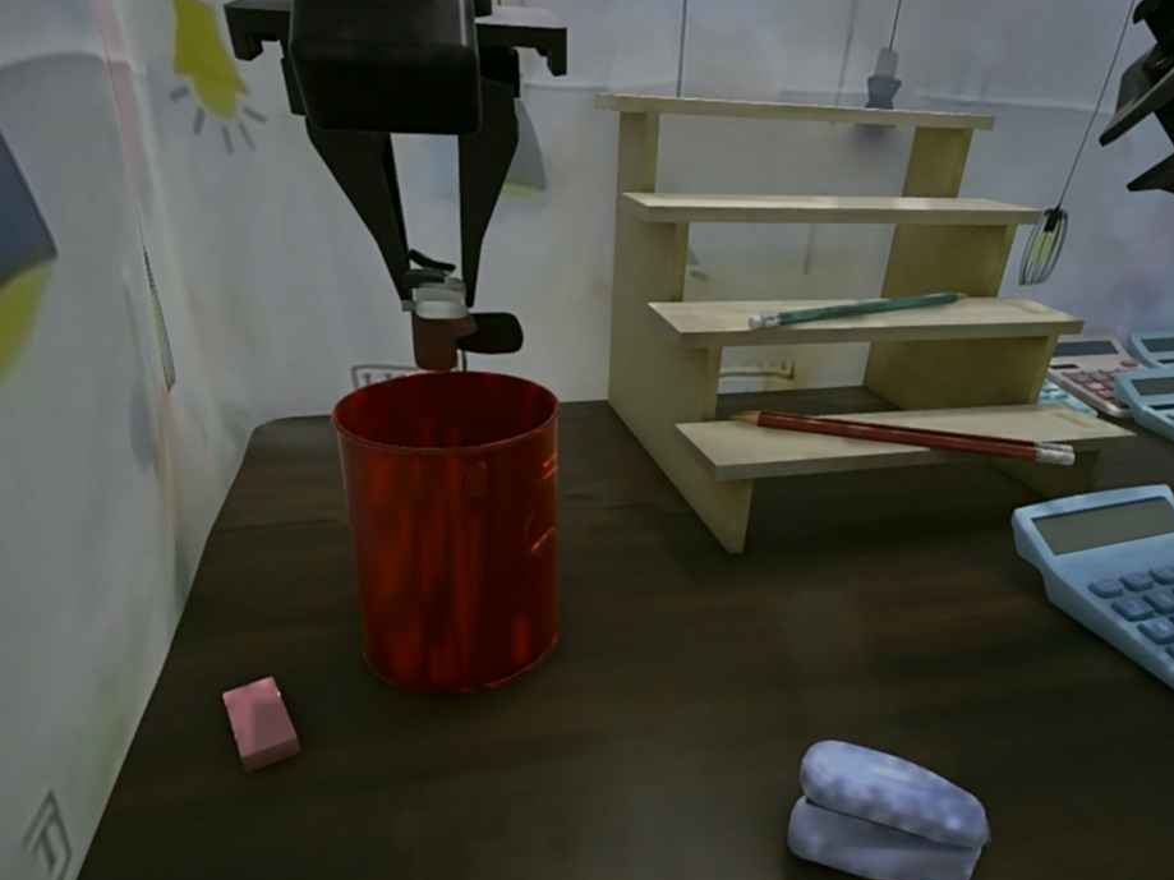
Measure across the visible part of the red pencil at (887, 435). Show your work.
True size: about 20.5 cm
Edge pixels: (729, 416), (1074, 459)
Size in pixels = sqrt((1074 - 729)^2 + (459 - 416)^2) = 348 px
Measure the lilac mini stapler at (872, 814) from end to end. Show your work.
True size: about 6.5 cm
Edge pixels: (804, 795), (988, 848)
Size in pixels = sqrt((988 - 804)^2 + (848 - 795)^2) = 191 px
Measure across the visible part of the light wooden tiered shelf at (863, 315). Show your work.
True size: about 33.3 cm
Edge pixels: (610, 326), (1048, 307)
Size in pixels = sqrt((1048 - 610)^2 + (326 - 307)^2) = 438 px
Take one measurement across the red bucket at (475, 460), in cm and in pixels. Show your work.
True size: about 8.9 cm
Edge pixels: (350, 532), (556, 532)
Size in pixels = 556 - 350 = 206 px
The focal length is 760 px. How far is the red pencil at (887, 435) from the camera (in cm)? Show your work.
Distance = focal length * true size / size in pixels = 760 * 20.5 / 348 = 44.8 cm
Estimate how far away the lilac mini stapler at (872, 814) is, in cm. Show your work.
Distance = focal length * true size / size in pixels = 760 * 6.5 / 191 = 25.9 cm
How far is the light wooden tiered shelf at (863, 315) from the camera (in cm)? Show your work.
Distance = focal length * true size / size in pixels = 760 * 33.3 / 438 = 57.8 cm
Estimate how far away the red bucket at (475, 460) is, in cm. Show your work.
Distance = focal length * true size / size in pixels = 760 * 8.9 / 206 = 32.8 cm
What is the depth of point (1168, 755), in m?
0.338
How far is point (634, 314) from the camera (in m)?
0.589
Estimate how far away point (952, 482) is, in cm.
57.2
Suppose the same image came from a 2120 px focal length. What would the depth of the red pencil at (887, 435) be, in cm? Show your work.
Distance = focal length * true size / size in pixels = 2120 * 20.5 / 348 = 124.9 cm
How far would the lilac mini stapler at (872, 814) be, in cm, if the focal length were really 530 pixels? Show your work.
Distance = focal length * true size / size in pixels = 530 * 6.5 / 191 = 18.0 cm
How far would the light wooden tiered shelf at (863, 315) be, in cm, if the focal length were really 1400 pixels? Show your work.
Distance = focal length * true size / size in pixels = 1400 * 33.3 / 438 = 106.4 cm
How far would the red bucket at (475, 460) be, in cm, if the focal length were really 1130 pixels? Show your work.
Distance = focal length * true size / size in pixels = 1130 * 8.9 / 206 = 48.8 cm
